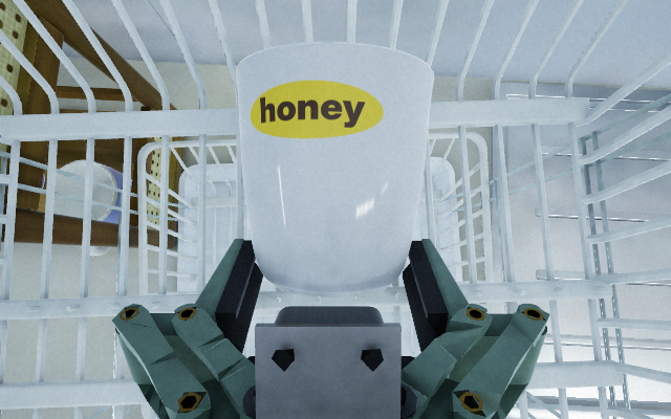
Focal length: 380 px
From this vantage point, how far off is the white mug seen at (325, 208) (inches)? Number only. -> 5.4
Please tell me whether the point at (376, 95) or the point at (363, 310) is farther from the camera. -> point at (376, 95)
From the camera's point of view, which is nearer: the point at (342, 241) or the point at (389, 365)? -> point at (389, 365)
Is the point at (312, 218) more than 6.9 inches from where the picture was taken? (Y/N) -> N
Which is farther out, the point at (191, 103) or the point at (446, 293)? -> point at (191, 103)
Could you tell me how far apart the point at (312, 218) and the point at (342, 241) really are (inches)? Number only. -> 0.5
